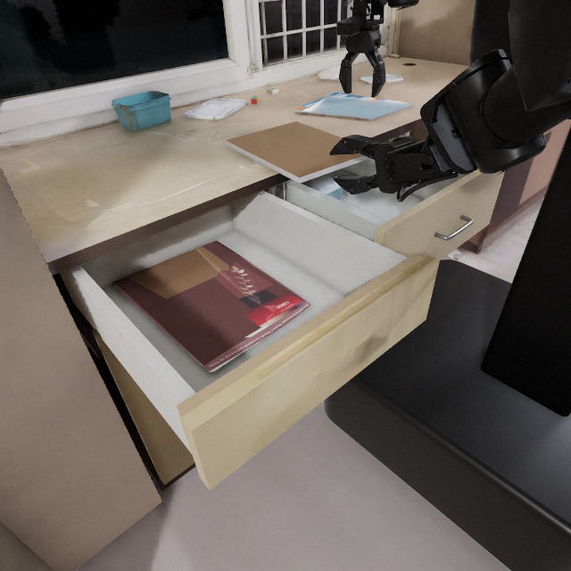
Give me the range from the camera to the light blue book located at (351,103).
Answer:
~114.4 cm.
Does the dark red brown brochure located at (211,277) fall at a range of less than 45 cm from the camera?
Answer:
No.
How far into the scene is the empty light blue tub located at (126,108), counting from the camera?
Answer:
~99.8 cm.
